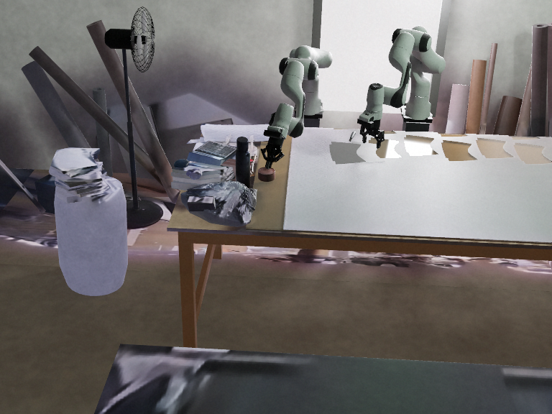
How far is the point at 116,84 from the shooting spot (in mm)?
4884

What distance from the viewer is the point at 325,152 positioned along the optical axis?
156.51 inches

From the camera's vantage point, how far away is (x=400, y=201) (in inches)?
137.54

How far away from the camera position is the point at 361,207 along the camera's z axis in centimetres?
343.4

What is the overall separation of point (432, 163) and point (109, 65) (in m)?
2.261

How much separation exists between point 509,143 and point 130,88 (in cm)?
246.8

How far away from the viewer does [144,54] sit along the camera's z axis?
457.6 centimetres

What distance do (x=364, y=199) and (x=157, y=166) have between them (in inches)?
81.70

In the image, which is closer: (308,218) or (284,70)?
(308,218)

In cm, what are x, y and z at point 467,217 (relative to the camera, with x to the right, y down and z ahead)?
(88.7, 4.8, 337.3)

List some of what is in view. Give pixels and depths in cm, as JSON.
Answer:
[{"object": "grey curved flat panel", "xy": [345, 149], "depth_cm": 399.4}, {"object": "material roll", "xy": [451, 129], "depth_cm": 516.3}, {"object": "leaning cardboard tube", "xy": [116, 131], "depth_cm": 526.7}, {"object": "large sheet", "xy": [315, 206], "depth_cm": 342.9}, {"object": "grey desk calculator", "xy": [206, 154], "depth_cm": 366.1}]

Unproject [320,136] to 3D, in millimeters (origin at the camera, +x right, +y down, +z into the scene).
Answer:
(257, -405, 4165)

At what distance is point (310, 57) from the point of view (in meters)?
4.018

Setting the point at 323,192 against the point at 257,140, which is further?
the point at 257,140

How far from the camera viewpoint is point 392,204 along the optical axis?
3466mm

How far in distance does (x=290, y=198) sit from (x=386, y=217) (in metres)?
0.470

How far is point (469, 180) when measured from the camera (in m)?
3.715

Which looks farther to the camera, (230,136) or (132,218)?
(132,218)
